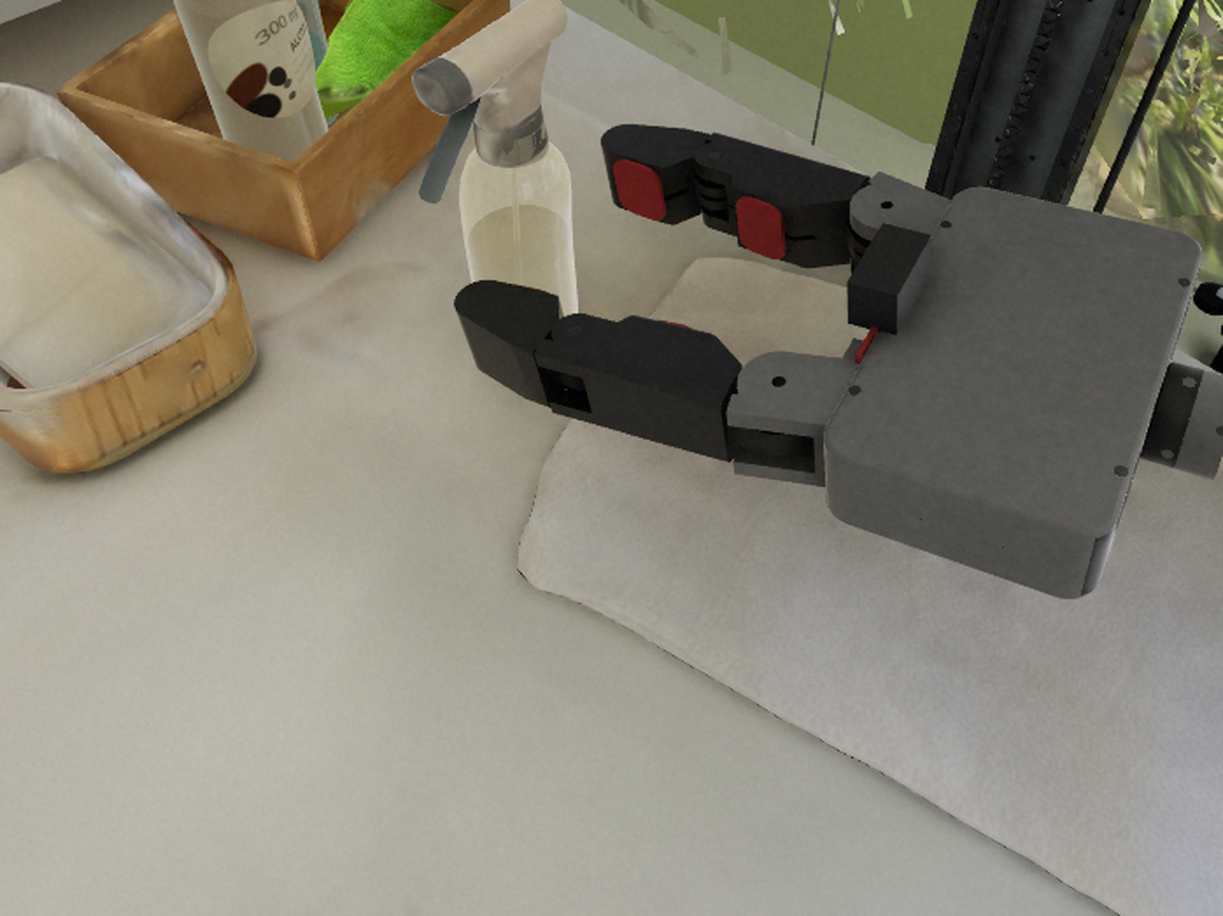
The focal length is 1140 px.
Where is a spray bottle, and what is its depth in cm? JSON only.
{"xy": [233, 28], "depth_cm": 58.6}
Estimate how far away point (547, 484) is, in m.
0.568
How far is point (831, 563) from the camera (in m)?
0.554
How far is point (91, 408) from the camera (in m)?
0.520
